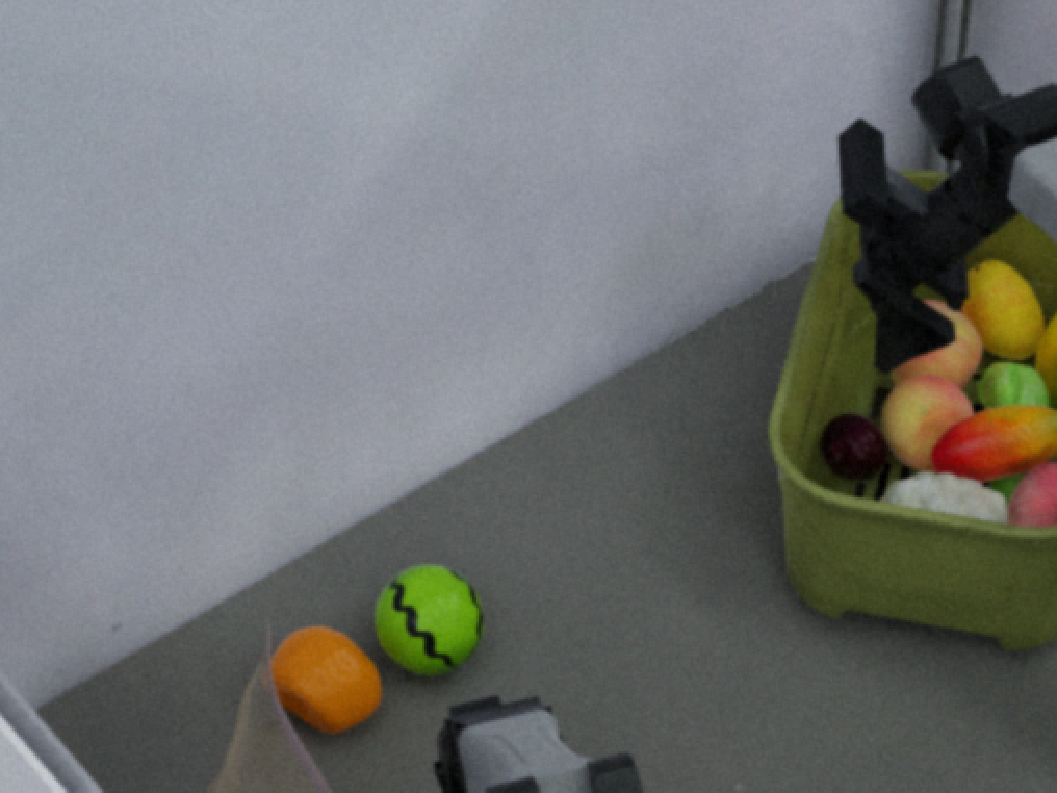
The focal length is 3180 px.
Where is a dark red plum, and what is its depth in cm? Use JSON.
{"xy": [849, 440], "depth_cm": 260.0}
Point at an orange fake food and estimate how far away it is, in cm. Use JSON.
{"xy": [342, 689], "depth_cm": 242.5}
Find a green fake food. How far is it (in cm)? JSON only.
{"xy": [431, 623], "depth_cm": 245.3}
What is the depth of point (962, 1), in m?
2.733
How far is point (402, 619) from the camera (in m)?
2.457
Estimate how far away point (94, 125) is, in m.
2.157
